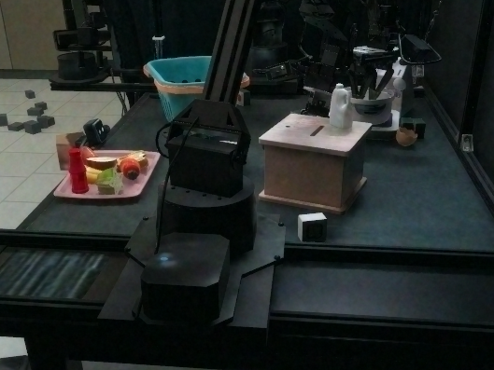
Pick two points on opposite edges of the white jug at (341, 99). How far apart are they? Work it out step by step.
Physical span ≈ 7.1 cm
Edges: (341, 83), (341, 128)
Span in the image = 128 − 83 = 45 px
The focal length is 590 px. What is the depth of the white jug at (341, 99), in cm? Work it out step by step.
Distance = focal length × physical span / span in the image = 590 × 7.1 / 45 = 93.1 cm
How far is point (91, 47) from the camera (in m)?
1.412
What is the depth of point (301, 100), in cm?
153.2
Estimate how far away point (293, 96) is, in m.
1.559
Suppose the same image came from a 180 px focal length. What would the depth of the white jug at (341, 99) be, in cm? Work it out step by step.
Distance = focal length × physical span / span in the image = 180 × 7.1 / 45 = 28.4 cm
